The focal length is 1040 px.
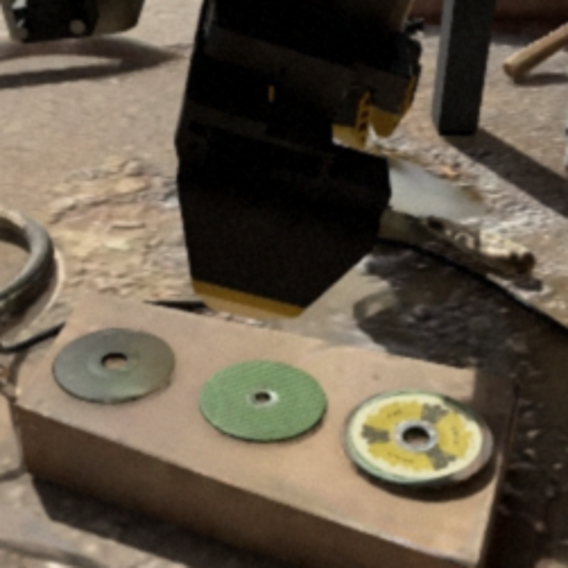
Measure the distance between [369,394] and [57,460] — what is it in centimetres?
18.9

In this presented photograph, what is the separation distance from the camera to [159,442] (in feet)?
1.922

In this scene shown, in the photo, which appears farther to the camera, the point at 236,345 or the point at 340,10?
the point at 236,345

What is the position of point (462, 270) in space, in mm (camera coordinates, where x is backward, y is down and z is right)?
(-851, -11, 147)

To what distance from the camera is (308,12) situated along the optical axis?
0.991 feet

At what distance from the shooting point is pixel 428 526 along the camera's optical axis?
0.536 meters

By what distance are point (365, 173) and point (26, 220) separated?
1.983 ft

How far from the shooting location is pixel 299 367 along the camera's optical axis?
0.646 metres

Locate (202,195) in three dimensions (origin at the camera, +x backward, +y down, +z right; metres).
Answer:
(-0.290, -0.025, -0.023)

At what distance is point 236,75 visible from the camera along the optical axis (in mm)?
297

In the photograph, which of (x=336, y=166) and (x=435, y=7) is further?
(x=435, y=7)

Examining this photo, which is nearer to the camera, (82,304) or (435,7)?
(82,304)

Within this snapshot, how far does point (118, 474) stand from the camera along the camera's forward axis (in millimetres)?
601

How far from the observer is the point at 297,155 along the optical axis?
0.971 feet

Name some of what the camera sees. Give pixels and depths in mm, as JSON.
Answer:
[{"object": "light brown block", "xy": [290, 517], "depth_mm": 552}, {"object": "grey-green disc", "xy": [109, 385], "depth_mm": 620}, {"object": "yellow grinding disc", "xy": [460, 449], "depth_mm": 575}]

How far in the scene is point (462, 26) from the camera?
1012 millimetres

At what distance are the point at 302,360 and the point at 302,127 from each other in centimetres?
37.0

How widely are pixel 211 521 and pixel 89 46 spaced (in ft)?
2.363
